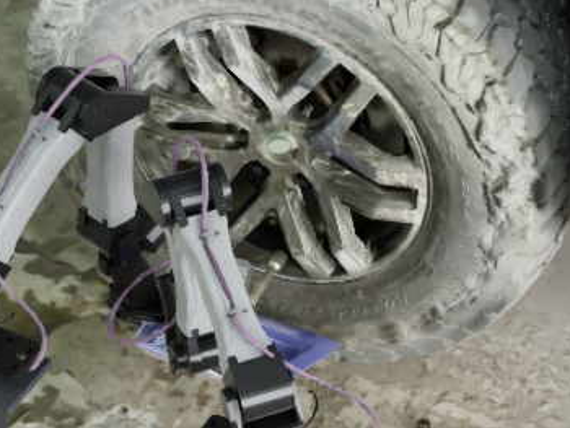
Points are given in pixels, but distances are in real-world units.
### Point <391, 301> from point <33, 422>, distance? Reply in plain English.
I'd say 0.58 meters.

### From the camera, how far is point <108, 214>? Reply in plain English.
2.60 meters, roughly.

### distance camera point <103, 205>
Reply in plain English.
Looks like 2.60 meters.

